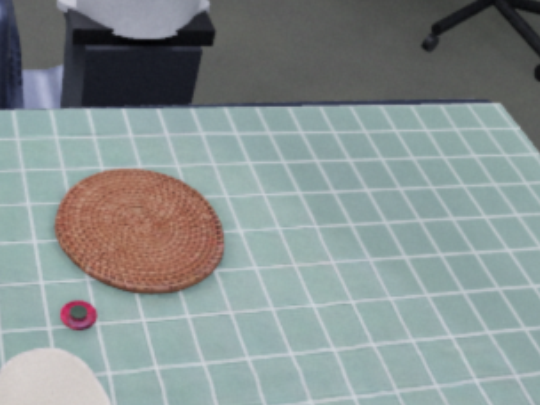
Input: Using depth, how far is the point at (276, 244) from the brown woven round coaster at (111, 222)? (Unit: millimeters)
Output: 154
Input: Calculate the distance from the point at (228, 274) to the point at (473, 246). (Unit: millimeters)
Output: 258
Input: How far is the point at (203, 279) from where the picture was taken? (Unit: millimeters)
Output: 698
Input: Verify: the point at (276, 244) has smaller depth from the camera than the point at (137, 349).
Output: No
